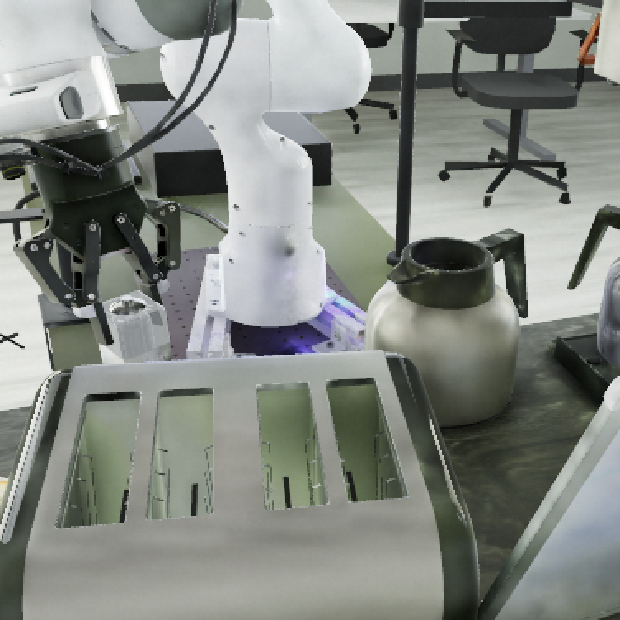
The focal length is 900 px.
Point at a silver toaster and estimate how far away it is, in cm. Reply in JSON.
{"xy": [254, 513], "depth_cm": 51.8}
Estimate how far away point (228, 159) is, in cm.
114.8
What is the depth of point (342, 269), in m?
1.54
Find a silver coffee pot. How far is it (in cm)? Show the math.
Position in the image: (450, 292)
Edge pixels: (446, 237), (446, 428)
Apparent size = 428 − 237 = 191 px
Actual size ≈ 20.3 cm
Distance from the camera = focal length × actual size / apparent size = 900 × 20.3 / 191 = 95.7 cm
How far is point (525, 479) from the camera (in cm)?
87.1
